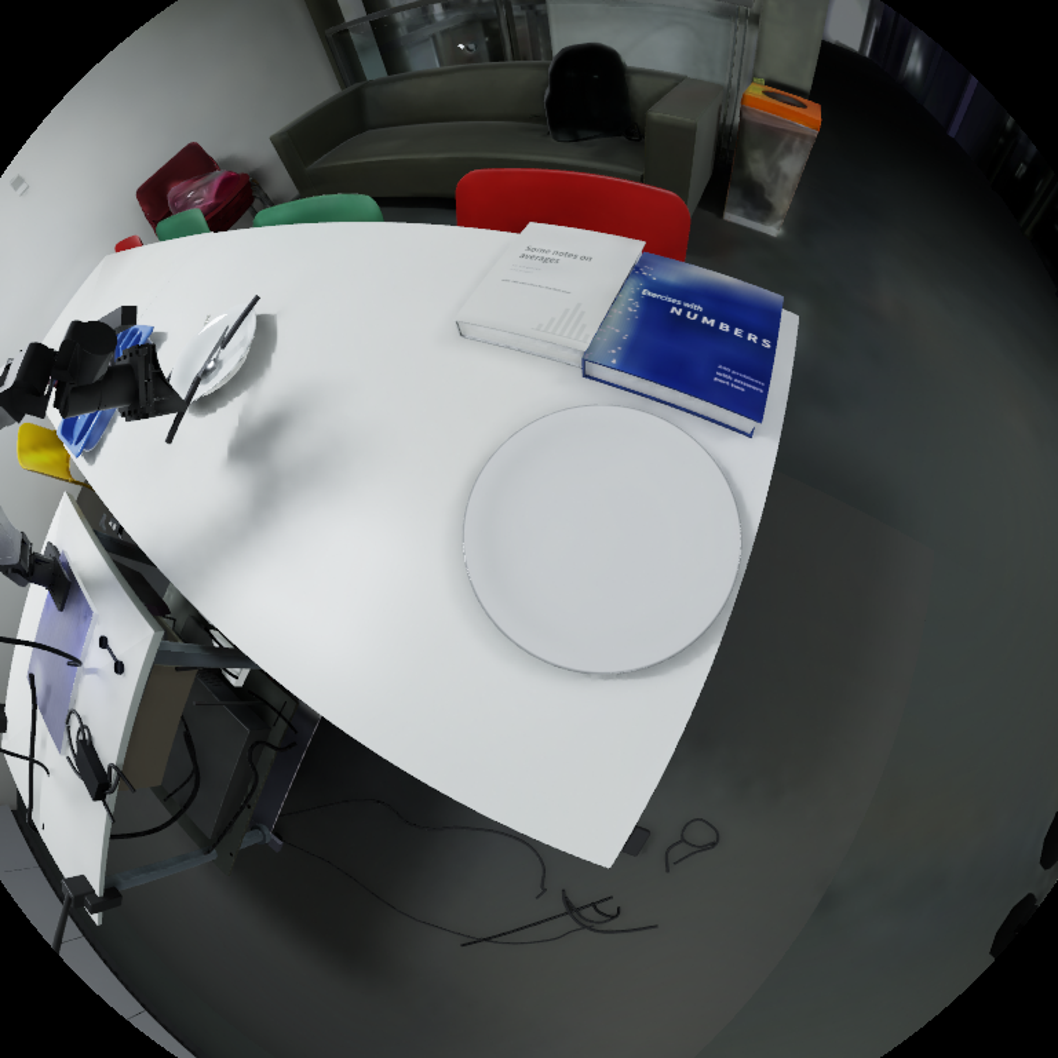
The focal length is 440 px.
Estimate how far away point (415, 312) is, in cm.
57.9
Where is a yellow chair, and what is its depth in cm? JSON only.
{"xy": [43, 447], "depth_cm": 84.8}
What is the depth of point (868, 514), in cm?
111.7
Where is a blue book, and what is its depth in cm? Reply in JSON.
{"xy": [653, 347], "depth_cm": 46.7}
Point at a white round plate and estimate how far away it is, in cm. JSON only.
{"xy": [621, 553], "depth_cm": 43.3}
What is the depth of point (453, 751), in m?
0.40
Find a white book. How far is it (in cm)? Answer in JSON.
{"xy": [571, 269], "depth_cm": 52.3}
